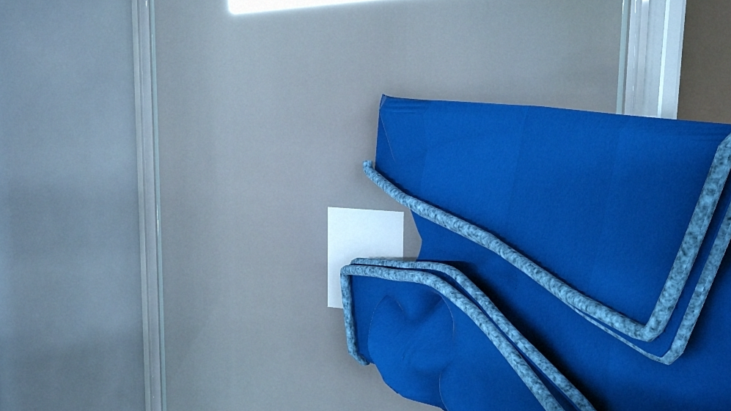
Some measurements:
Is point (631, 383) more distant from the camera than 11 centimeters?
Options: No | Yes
Yes
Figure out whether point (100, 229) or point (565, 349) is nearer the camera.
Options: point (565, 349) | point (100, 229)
point (565, 349)
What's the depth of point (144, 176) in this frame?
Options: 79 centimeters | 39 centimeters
39 centimeters
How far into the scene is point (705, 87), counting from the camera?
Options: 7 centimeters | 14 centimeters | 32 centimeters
32 centimeters
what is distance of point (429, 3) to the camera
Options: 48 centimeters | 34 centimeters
34 centimeters
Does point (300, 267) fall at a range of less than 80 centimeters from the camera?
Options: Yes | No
Yes
